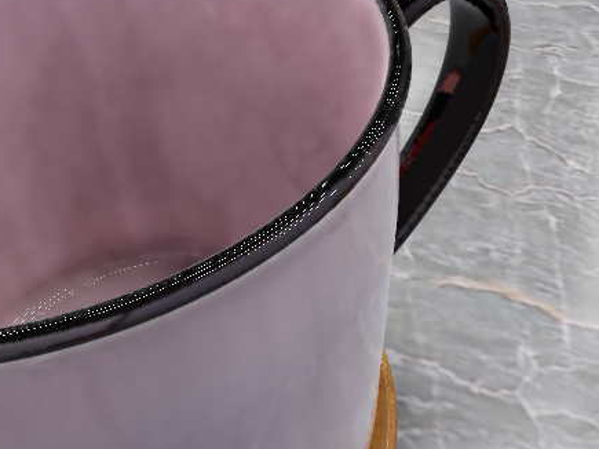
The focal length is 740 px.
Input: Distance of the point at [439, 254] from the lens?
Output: 7.7 inches
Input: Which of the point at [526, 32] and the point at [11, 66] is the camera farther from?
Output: the point at [526, 32]
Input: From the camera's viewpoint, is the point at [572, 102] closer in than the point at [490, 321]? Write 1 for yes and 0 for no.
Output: 0
